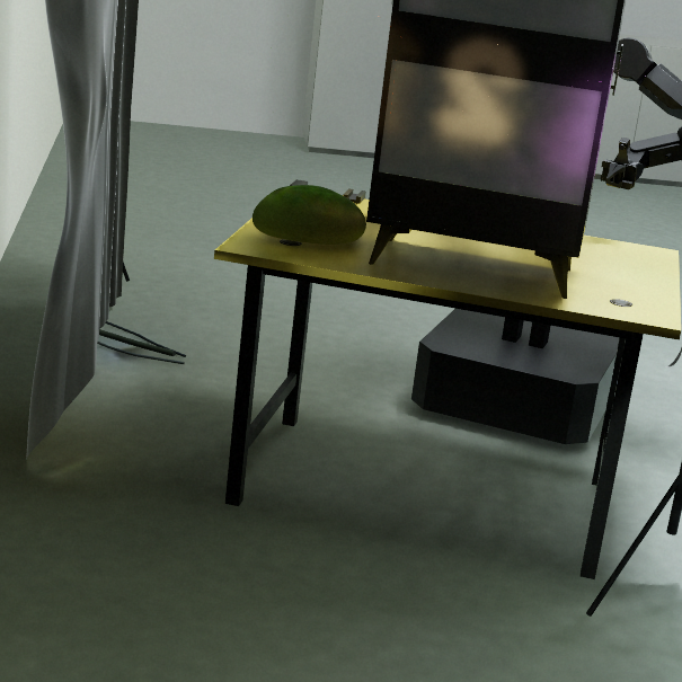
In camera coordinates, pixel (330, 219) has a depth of 3.64 m.
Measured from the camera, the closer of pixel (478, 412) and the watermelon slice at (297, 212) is the watermelon slice at (297, 212).
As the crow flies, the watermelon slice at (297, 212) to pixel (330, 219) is 0.09 m.
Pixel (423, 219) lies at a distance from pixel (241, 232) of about 0.53 m.
